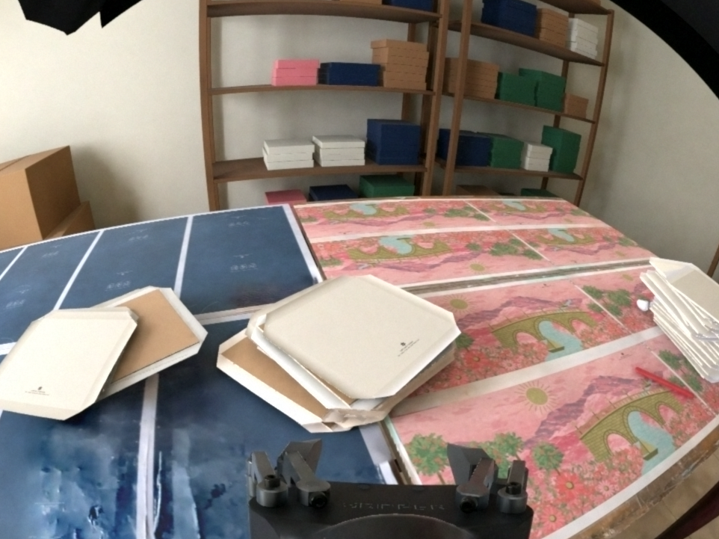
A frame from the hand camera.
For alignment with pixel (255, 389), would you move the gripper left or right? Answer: Pretty sure it's left.
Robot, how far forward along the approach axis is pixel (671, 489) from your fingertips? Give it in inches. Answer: Estimated 5.9 in.
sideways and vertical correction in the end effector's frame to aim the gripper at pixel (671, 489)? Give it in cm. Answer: Aligning the claw with pixel (671, 489) in the gripper's own frame takes 37.7 cm to the right and 14.0 cm down.
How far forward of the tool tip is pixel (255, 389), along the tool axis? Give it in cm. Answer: About 23.7 cm, forward only.
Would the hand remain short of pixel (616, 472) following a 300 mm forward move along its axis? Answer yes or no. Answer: No.
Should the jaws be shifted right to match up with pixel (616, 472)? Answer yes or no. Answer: Yes.
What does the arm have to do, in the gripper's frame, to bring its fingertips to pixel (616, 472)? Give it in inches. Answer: The fingertips will meet pixel (616, 472) after a gripper-frame move of 11.6 in to the right, 4.3 in down and 7.0 in forward.
